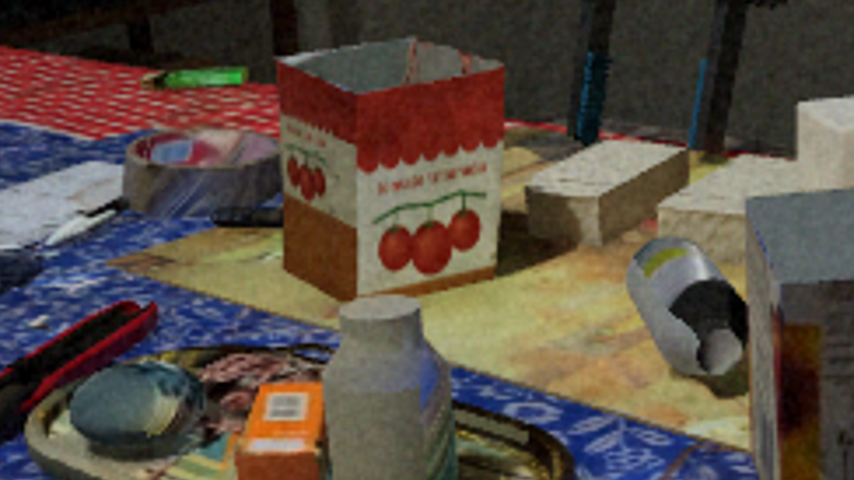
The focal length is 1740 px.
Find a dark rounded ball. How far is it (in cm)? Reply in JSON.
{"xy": [159, 404], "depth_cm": 66.9}
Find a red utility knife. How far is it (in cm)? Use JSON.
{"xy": [131, 320], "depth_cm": 82.1}
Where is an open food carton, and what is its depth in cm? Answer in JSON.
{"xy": [852, 345], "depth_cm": 53.7}
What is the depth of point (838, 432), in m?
0.559
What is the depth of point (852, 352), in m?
0.538
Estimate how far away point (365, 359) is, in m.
0.591
